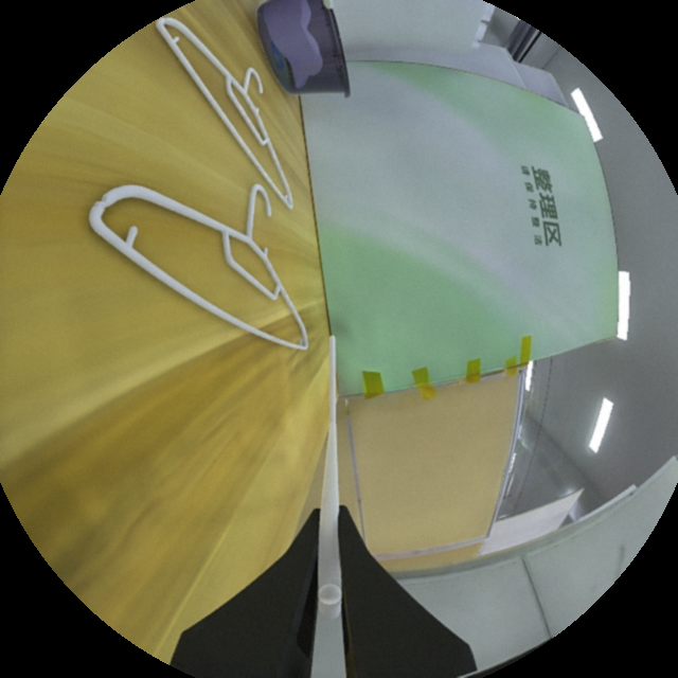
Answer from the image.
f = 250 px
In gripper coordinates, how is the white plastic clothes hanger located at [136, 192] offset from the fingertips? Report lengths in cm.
12 centimeters to the left, 16 centimeters up and 4 centimeters forward

